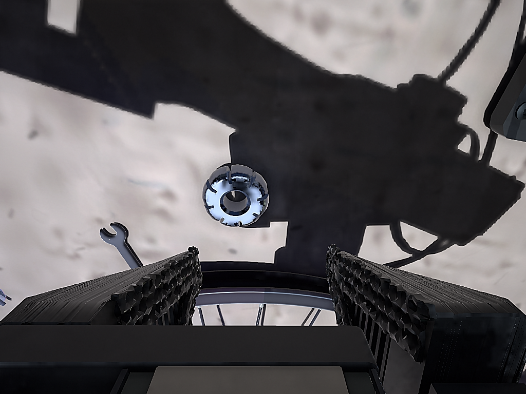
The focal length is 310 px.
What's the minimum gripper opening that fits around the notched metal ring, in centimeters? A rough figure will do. 4 cm
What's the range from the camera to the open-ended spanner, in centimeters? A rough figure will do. 21 cm
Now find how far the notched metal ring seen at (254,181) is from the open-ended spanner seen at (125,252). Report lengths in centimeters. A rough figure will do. 11 cm
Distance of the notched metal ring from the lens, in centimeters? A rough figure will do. 18 cm
